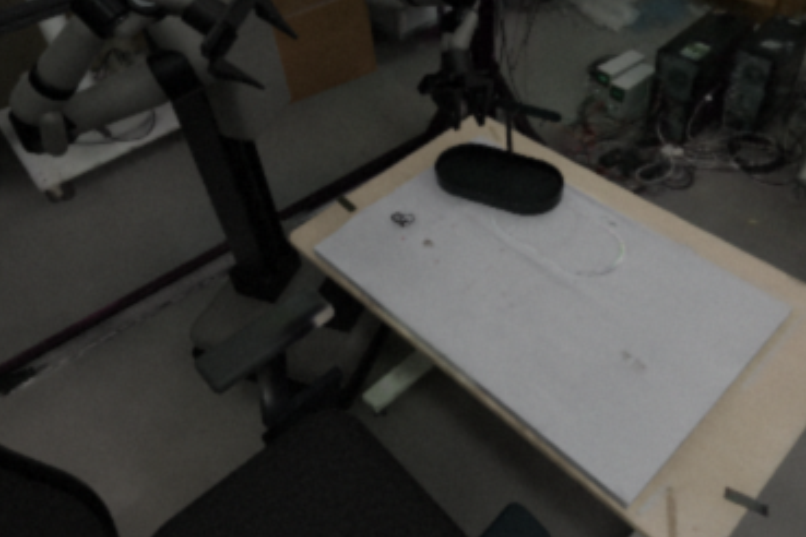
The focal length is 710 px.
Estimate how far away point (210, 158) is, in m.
1.624
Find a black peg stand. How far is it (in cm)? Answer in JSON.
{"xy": [505, 184], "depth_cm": 156.7}
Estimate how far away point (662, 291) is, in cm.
132.7
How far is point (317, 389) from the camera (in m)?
1.457
